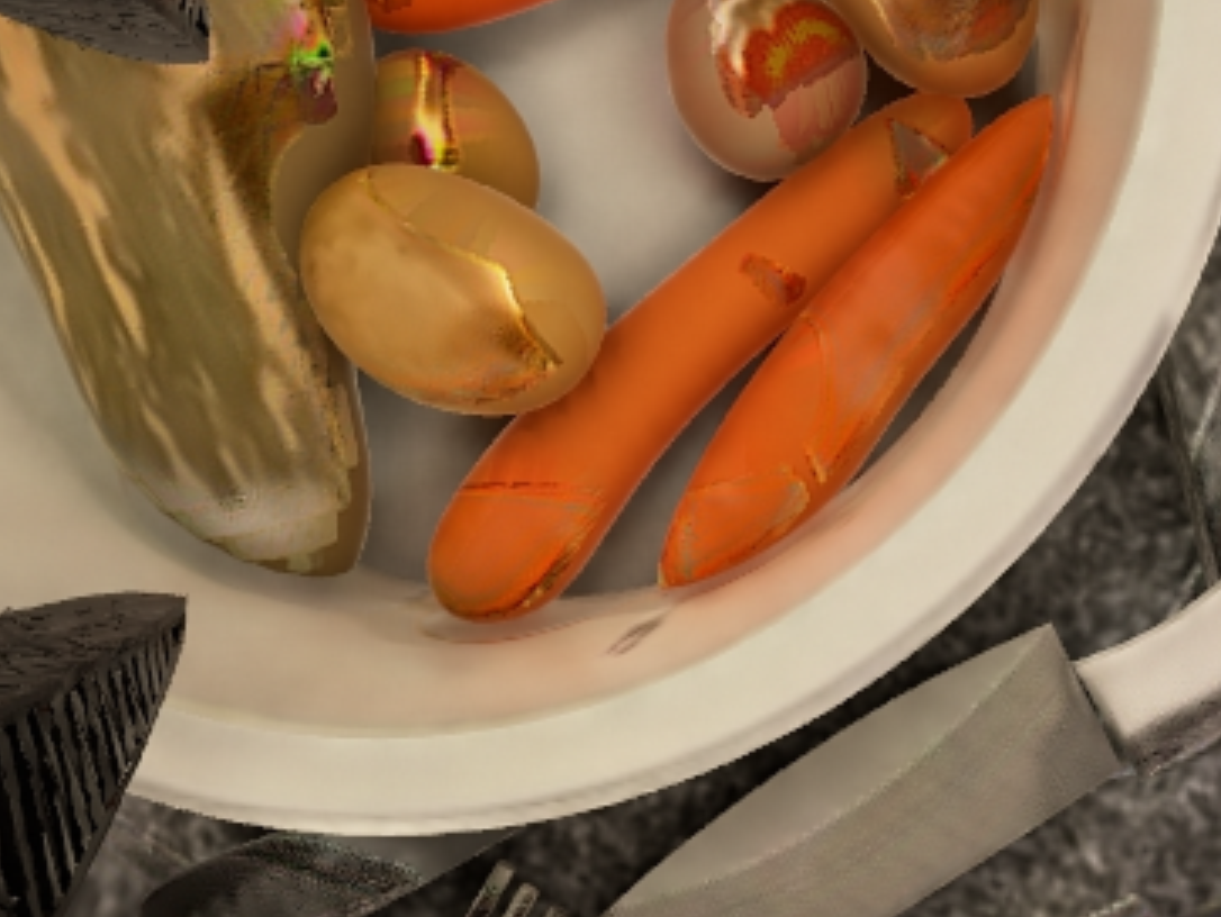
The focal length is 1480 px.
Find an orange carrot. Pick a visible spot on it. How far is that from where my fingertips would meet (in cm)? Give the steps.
Where the fingertips would meet: at (191, 331), depth ≈ 19.3 cm
Orange carrot: at (514, 500), depth ≈ 27.5 cm
Forward = object depth − fingertip depth = 27.5 − 19.3 = 8.2 cm
Right of the fingertips ≈ 2.6 cm
Down from the fingertips ≈ 2.7 cm
Total distance = √(forward² + right² + down²) = √(8.2² + 2.6² + 2.7²) = 9.0 cm
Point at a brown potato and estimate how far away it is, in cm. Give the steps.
Position in the image: (430, 268)
Edges: (303, 220), (591, 364)
Apparent size = √((591 − 303)² + (364 − 220)²) = 322 px
Real size ≈ 5.6 cm
Distance = focal length × real size ÷ apparent size = 1480 × 5.6 ÷ 322 = 25.7 cm
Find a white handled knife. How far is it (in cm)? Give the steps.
Position in the image: (882, 834)
Edges: (968, 661), (1055, 812)
Apparent size = √((1055 − 968)² + (812 − 661)²) = 174 px
Real size ≈ 3.2 cm
Distance = focal length × real size ÷ apparent size = 1480 × 3.2 ÷ 174 = 27.2 cm
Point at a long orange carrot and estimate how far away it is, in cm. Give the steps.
Position in the image: (824, 402)
Edges: (684, 586), (1048, 94)
Apparent size = √((1048 − 684)² + (586 − 94)²) = 612 px
Real size ≈ 11.3 cm
Distance = focal length × real size ÷ apparent size = 1480 × 11.3 ÷ 612 = 27.3 cm
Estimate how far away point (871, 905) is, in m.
0.282
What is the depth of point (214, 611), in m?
0.256
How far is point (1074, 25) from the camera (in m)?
0.265
